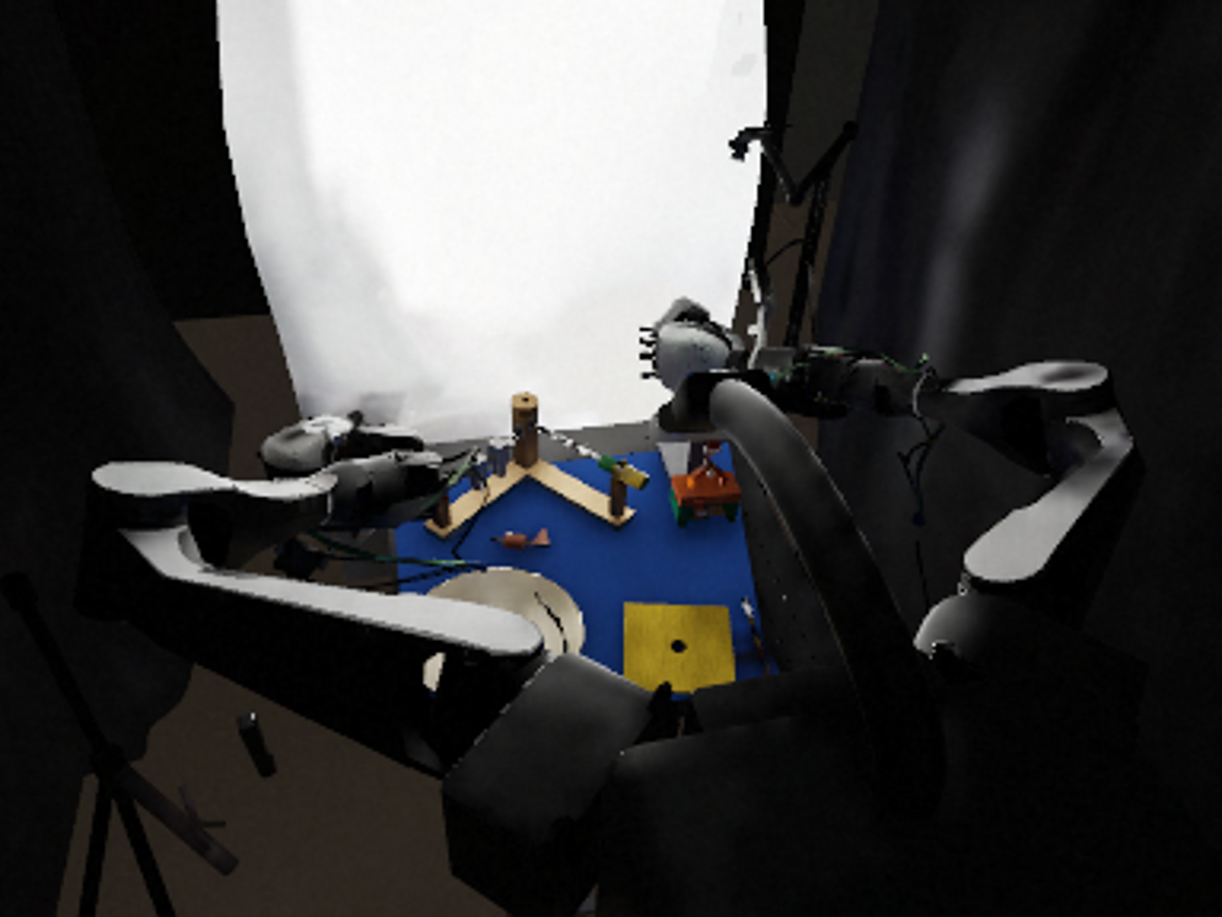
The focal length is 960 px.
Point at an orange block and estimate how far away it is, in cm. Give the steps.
Location: (695, 504)
Edge pixels: (669, 497), (741, 490)
Apparent size = √((741 − 669)² + (497 − 490)²) = 72 px
Physical size ≈ 9.4 cm
Distance from the camera = focal length × physical size ÷ apparent size = 960 × 9.4 ÷ 72 = 125.3 cm
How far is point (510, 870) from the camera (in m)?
0.49
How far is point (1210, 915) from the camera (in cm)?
41.1
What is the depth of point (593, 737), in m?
0.51
